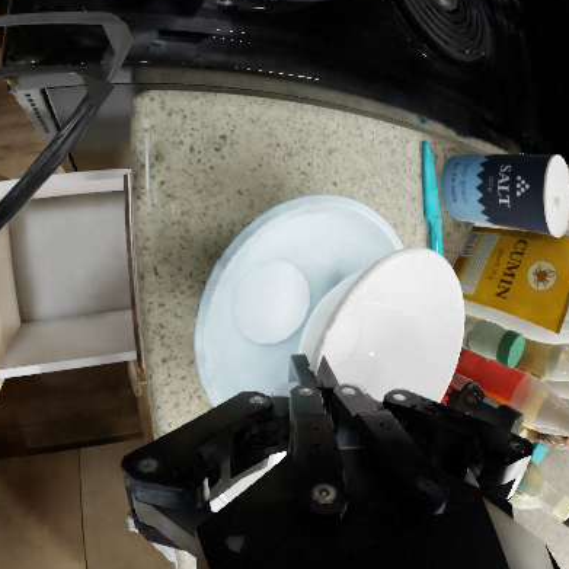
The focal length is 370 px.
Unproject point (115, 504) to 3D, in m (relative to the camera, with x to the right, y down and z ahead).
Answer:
(-0.429, 0.565, 0.749)

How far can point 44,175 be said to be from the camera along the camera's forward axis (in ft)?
0.380

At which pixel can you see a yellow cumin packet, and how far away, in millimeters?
(537, 284), 336 millimeters

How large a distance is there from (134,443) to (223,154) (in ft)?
3.480

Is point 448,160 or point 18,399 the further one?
point 18,399

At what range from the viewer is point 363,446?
10.1cm

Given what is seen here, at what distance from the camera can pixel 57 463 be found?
0.864 metres

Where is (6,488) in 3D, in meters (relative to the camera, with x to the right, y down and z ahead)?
(-0.787, 0.568, 0.705)

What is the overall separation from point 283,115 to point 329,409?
0.827ft

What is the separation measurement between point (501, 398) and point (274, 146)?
0.369 metres

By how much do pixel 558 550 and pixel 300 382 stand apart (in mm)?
739

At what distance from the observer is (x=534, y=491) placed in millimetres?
378

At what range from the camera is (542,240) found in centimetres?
35.2

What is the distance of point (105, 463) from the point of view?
2.972ft

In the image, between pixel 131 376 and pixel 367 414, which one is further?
pixel 131 376

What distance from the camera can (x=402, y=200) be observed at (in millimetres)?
377

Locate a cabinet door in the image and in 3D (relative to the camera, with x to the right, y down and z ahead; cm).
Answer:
(37, 511), at (-63.4, 58.1, 65.7)

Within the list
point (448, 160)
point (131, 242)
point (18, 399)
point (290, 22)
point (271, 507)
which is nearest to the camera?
point (271, 507)

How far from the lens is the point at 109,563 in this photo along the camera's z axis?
560mm
